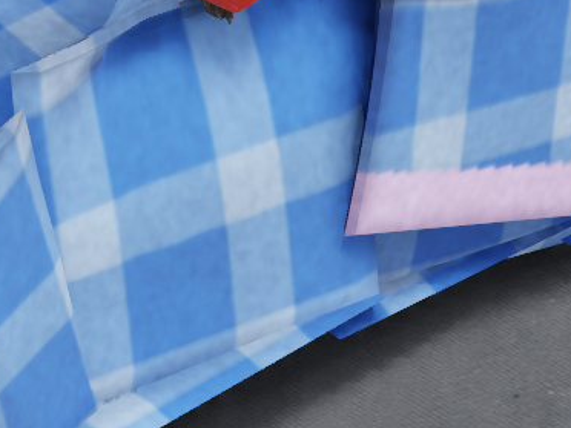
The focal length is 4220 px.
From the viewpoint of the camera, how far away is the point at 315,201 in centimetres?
91.8

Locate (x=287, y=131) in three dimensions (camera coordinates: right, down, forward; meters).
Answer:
(0.000, -0.018, 0.909)

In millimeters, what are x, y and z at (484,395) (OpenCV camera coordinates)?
(45, 41, 959)

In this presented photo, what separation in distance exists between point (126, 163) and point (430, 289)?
0.095 m

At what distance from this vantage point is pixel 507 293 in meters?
0.982

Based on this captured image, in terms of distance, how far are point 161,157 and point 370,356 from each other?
0.094 metres

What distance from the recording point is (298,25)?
90.7 centimetres

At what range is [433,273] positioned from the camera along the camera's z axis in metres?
0.957

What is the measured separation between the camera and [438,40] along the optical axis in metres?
0.910

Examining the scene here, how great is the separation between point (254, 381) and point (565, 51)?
104mm

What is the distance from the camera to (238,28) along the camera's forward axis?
901 millimetres

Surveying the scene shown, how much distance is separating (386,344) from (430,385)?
0.62 inches

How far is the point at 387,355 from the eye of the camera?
0.965 meters

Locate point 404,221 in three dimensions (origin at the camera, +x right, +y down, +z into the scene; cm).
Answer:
(2.6, 0.2, 92.9)

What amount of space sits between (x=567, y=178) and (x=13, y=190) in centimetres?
14.7

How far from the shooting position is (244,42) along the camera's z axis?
0.902 m

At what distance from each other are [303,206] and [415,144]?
2.8 centimetres

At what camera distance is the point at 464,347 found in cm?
96.9
